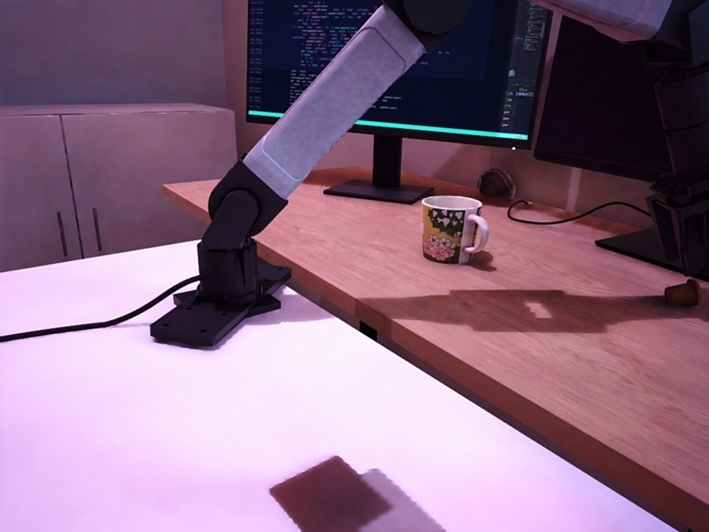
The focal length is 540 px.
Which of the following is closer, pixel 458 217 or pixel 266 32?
pixel 458 217

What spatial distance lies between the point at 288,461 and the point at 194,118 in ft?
5.446

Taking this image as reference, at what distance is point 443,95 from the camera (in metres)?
1.007

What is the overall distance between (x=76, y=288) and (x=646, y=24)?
661 millimetres

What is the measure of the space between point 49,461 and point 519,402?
350 mm

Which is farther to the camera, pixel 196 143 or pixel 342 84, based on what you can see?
pixel 196 143

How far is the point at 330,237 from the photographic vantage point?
84.5 cm

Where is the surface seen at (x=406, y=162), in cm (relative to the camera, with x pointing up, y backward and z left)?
(27.7, -144.1, -13.8)

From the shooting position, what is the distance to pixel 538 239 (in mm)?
861

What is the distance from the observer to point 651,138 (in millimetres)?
773

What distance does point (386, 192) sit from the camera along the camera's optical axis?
1.122 m

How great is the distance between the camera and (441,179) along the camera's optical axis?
134.3 centimetres

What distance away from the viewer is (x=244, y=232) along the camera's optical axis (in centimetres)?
52.8

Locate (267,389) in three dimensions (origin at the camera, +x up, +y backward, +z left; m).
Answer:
(-0.101, -0.441, 0.071)

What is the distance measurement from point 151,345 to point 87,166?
1381 millimetres

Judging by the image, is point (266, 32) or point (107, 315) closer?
point (107, 315)

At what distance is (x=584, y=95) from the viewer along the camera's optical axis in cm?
86.4
